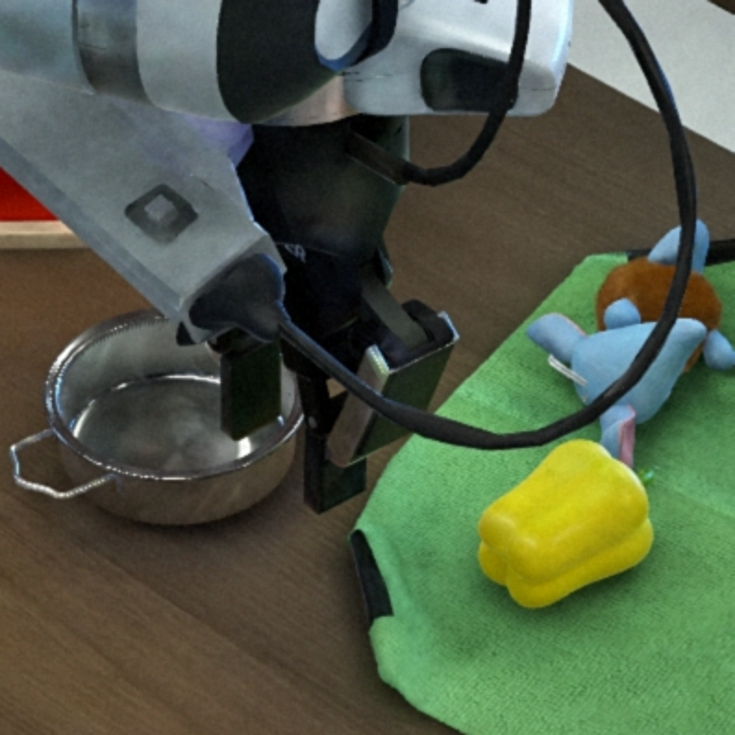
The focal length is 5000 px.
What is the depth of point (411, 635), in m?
1.789
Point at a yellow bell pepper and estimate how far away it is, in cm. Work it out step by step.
Pixel: (582, 541)
Edges: (505, 584), (634, 473)
Apparent size = sqrt((634 - 505)^2 + (584 - 473)^2) = 170 px
True size: about 6.1 cm
Distance from the camera = focal length * true size / apparent size = 5000 * 6.1 / 170 = 179.4 cm
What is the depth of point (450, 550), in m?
1.827
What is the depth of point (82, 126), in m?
1.583
